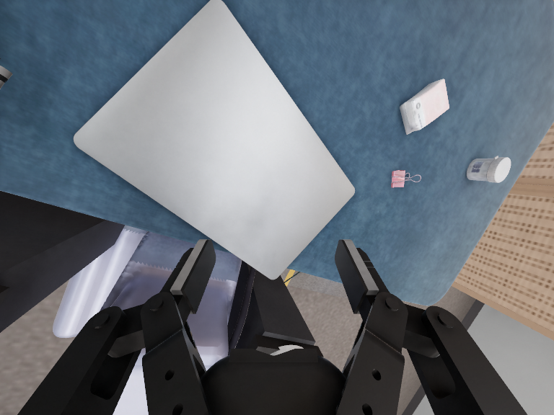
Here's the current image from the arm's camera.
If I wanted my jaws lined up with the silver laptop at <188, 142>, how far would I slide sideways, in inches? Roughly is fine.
Around 4 inches left.
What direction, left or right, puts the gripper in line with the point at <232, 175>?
From what I can see, left.
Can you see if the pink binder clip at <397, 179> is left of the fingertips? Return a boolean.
false
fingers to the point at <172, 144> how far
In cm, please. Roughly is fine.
Distance is 17 centimeters.
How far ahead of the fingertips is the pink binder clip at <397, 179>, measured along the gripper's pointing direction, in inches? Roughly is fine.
Looks like 8 inches.
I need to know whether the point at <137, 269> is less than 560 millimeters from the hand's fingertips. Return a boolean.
true
